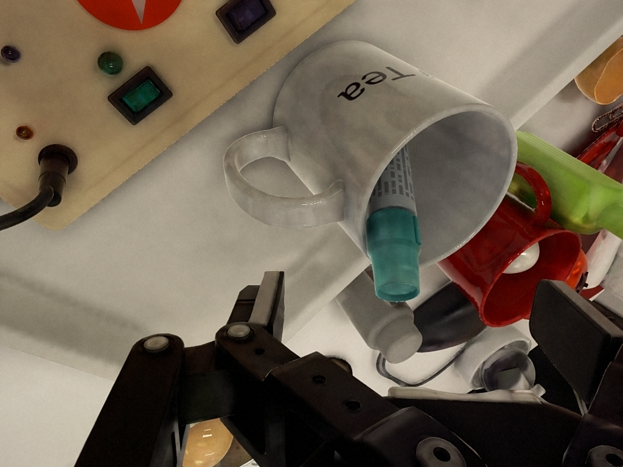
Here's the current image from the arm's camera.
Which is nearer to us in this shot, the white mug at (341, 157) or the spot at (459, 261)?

The white mug at (341, 157).

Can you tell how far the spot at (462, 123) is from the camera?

About 22.2 cm.

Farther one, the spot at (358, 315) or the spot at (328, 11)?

The spot at (358, 315).

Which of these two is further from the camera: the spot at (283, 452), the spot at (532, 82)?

The spot at (532, 82).

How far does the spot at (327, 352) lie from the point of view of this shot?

About 41.0 cm.

